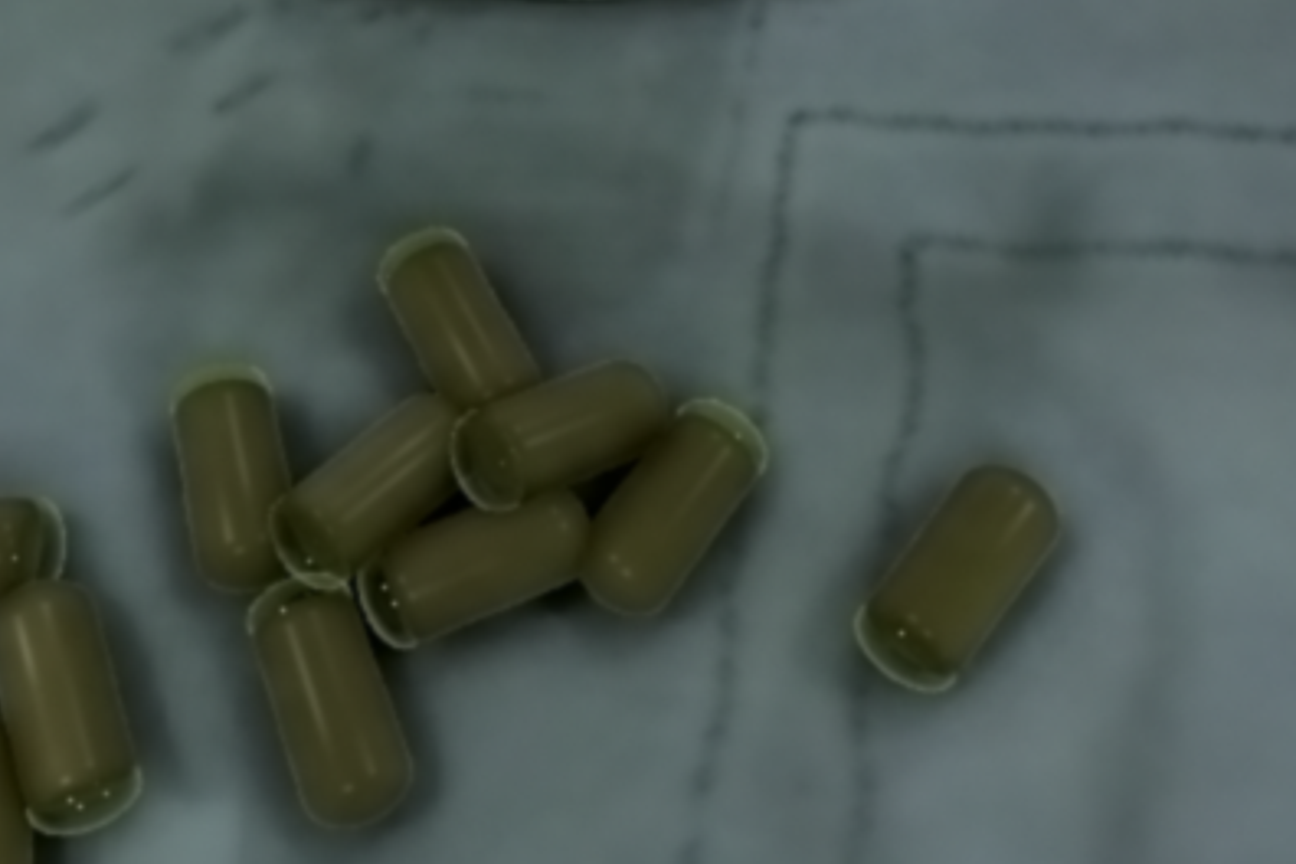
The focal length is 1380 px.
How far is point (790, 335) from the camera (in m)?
0.175
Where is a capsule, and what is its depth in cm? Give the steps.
Location: (361, 747)
Edge pixels: (289, 579), (369, 821)
Apparent span = sqrt((369 - 289)**2 + (821 - 579)**2) = 255 px
Actual span ~ 2.7 cm
Depth = focal length * actual span / apparent span = 1380 * 2.7 / 255 = 14.6 cm
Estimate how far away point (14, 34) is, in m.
0.194
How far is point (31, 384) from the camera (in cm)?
17.6
